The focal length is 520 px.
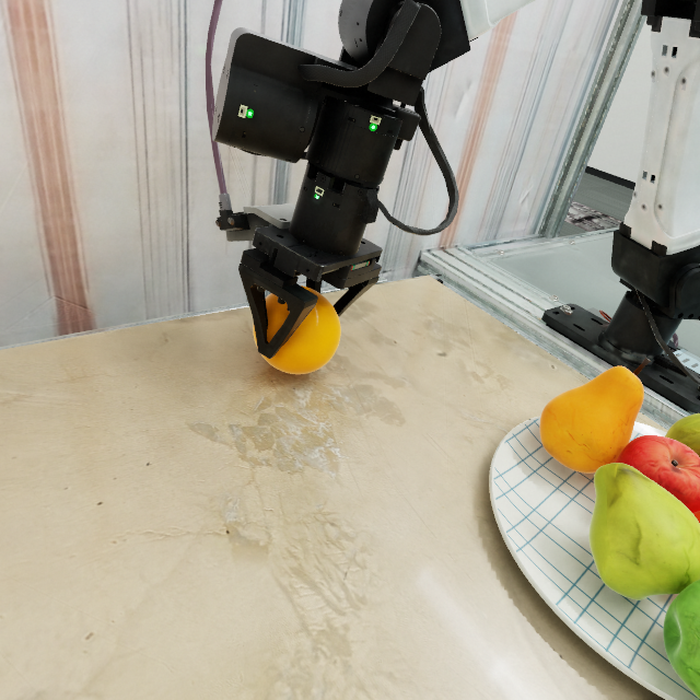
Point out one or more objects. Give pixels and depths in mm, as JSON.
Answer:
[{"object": "orange pear", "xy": [573, 428], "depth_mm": 386}, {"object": "yellow-green fruit", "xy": [664, 538], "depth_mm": 293}]

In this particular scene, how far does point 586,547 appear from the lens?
35.4 cm

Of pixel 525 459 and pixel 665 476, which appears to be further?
pixel 525 459

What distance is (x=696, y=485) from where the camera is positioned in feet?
1.127

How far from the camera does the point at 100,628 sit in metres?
0.266

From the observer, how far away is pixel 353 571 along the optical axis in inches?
12.46

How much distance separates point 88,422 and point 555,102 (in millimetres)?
766

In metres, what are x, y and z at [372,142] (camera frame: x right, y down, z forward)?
(0.015, -0.143, 0.361)

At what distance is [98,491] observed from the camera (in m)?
0.334

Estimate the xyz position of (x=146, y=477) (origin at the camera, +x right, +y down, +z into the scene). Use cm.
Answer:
(-13.6, 8.5, 34.9)

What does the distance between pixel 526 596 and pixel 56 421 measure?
0.341 metres

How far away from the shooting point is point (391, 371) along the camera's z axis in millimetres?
502

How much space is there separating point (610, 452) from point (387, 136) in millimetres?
279

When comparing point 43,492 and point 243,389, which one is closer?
point 43,492

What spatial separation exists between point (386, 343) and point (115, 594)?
338 millimetres

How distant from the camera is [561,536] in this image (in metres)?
0.358

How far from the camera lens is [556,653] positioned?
29.4 cm

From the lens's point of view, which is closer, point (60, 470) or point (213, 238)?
point (60, 470)
